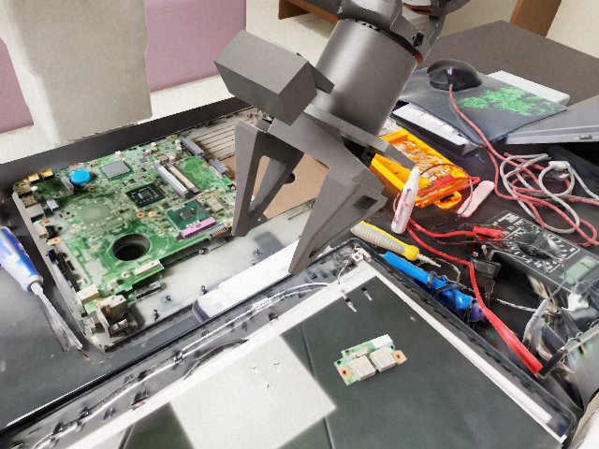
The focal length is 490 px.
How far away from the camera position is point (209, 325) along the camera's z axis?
390 millimetres

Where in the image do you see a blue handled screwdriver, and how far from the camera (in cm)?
[14, 262], 44.8 cm

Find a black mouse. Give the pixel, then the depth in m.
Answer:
[439,75], 0.760 m

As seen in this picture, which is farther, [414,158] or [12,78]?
[12,78]

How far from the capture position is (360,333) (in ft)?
1.253

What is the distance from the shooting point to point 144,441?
311 millimetres

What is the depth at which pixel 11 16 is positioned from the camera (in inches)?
24.41

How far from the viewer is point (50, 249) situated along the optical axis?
19.00 inches

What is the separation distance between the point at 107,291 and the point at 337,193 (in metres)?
0.264

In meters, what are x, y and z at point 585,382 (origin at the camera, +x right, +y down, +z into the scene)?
(0.246, 0.135, 0.419)

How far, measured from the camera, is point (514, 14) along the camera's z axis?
1.877m

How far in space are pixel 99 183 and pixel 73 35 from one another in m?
0.269

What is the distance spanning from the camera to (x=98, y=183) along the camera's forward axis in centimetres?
54.8

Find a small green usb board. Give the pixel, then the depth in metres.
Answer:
[352, 366], 0.355 metres

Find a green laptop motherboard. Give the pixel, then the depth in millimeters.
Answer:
(196,199), 534 millimeters

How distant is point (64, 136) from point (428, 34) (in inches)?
24.40

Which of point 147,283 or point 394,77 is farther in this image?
point 147,283

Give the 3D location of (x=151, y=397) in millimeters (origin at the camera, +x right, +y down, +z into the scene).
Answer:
(-104, 121, 342)

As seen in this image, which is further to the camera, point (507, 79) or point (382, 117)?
point (507, 79)

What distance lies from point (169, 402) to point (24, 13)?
55.7cm

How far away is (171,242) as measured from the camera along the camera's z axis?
49.0cm
